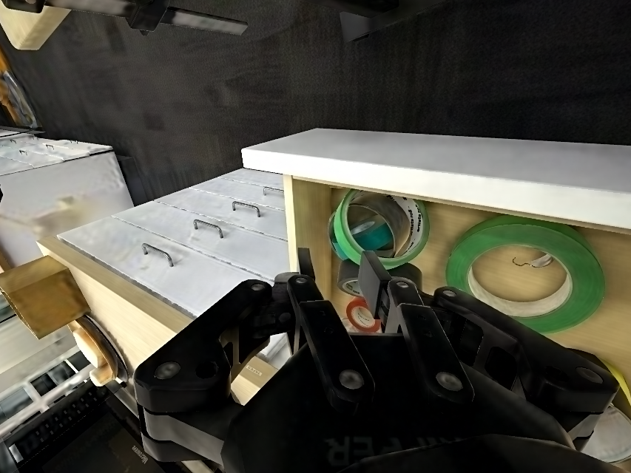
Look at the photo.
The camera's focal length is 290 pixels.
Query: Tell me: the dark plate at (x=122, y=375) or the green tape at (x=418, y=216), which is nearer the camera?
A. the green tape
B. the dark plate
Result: A
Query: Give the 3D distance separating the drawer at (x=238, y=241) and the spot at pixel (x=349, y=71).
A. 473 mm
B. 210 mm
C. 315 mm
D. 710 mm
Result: D
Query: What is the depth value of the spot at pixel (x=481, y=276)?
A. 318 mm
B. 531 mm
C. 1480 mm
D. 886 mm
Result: A
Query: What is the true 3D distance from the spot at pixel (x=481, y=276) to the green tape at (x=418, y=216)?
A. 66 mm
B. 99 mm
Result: B
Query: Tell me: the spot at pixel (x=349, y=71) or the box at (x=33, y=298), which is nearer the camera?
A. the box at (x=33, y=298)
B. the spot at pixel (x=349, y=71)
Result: A
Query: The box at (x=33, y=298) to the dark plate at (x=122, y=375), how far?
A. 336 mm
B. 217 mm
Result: A
